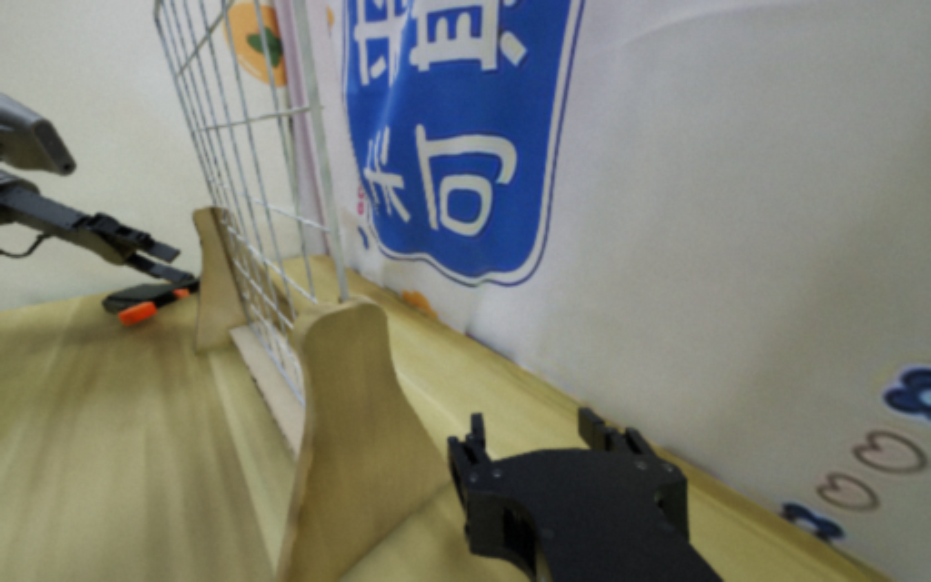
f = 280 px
Q: Is pixel (522, 430) at a distance of less than 0.07 m from the tips of the gripper fingers? Yes or no?
A: No
Q: How far forward of the tool tip is pixel (137, 424), along the tool axis?
A: 0.108 m
Q: What's the planar correction from the current tool axis to pixel (70, 541)?
A: 0.317 m left, then 0.088 m down
